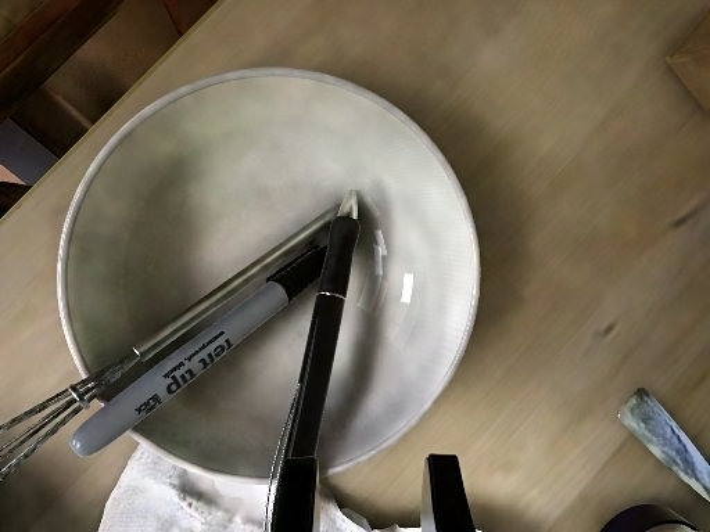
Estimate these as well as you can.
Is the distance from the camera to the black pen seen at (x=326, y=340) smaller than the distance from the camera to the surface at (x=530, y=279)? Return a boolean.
True
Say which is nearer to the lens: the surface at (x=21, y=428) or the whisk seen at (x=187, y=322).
It looks like the whisk seen at (x=187, y=322) is nearer.
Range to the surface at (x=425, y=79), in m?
Maybe 0.228 m.
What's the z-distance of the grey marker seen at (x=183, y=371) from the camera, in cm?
About 16.7 cm.
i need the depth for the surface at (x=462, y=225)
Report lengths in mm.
Roughly 185 mm from the viewpoint.
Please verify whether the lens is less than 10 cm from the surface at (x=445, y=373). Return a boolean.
False
